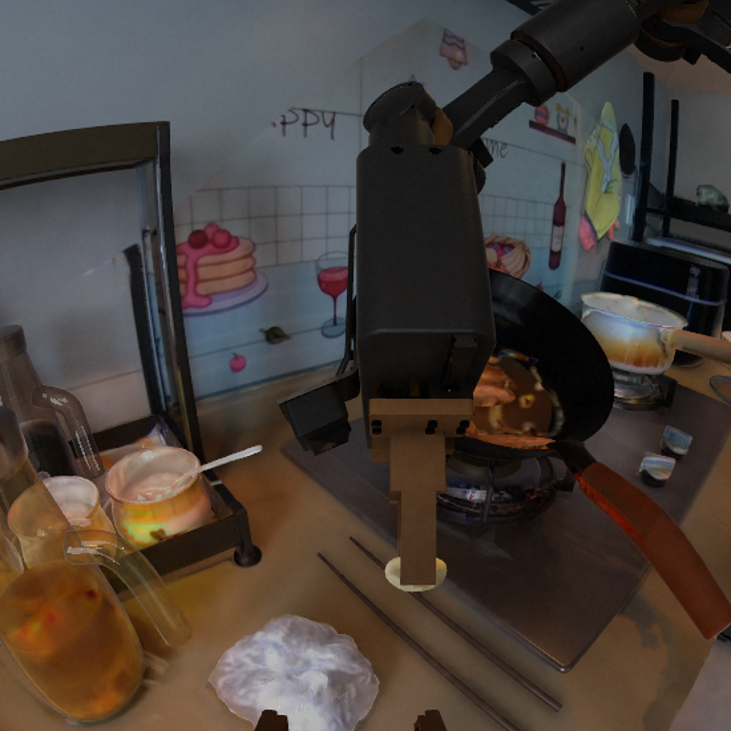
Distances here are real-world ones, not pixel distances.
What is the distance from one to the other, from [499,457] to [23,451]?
0.371 meters

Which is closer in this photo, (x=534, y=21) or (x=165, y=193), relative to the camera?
(x=534, y=21)

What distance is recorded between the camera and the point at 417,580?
15.9cm

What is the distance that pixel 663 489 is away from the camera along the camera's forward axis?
0.469 meters

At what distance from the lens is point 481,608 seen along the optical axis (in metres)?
0.332

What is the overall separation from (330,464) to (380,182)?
1.312 feet

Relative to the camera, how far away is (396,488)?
0.171 meters

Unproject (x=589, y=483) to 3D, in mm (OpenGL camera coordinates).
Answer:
(171, -87, -321)

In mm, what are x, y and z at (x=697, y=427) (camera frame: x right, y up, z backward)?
(529, -87, -613)

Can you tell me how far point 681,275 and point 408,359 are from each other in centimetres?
93.2

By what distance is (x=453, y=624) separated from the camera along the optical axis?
12.46 inches

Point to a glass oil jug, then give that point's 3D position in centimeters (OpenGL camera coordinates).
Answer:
(48, 618), at (-17.0, -13.2, -18.3)

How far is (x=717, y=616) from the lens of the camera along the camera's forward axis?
0.196 m

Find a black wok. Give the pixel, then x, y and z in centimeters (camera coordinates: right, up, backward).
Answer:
(540,366), at (22.1, 0.1, -56.6)

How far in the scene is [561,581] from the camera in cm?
35.3

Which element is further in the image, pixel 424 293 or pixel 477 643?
pixel 477 643

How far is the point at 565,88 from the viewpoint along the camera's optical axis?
11.35 inches

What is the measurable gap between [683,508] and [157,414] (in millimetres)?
623

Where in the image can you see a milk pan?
(646, 330)

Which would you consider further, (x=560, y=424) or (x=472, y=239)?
(x=560, y=424)

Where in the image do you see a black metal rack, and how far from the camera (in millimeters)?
(103, 156), 291 millimeters
